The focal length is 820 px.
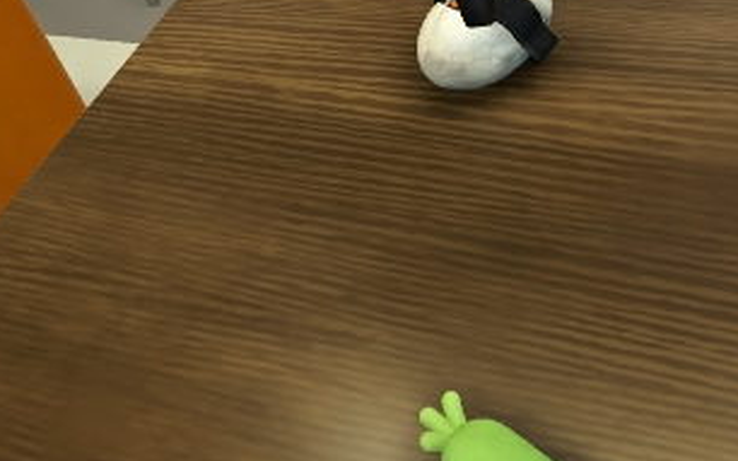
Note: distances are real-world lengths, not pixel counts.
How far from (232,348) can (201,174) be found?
0.07 m

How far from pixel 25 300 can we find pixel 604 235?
18.3 centimetres

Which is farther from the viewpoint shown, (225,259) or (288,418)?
(225,259)

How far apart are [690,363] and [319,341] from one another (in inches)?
4.01

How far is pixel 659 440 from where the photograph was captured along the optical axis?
0.656 feet

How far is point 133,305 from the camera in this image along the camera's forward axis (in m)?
0.26

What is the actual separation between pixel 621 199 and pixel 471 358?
70 mm

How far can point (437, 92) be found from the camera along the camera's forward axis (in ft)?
0.97

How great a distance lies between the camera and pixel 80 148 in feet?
1.03

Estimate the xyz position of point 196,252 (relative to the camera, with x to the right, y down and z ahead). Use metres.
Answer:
(-0.055, 0.006, 0.270)

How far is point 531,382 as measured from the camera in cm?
21.7

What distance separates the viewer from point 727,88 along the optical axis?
0.27 m

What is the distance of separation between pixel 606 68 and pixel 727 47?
4.4 centimetres

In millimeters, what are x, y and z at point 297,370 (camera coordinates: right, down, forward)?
(-19, 38, 234)

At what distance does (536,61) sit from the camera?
0.28 meters

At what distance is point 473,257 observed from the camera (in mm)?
246

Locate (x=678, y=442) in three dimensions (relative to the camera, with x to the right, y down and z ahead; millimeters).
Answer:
(76, 51, 199)

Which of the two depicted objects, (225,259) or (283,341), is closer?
(283,341)

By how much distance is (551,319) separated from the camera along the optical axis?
22.7 cm

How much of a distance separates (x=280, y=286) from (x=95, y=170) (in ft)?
0.32
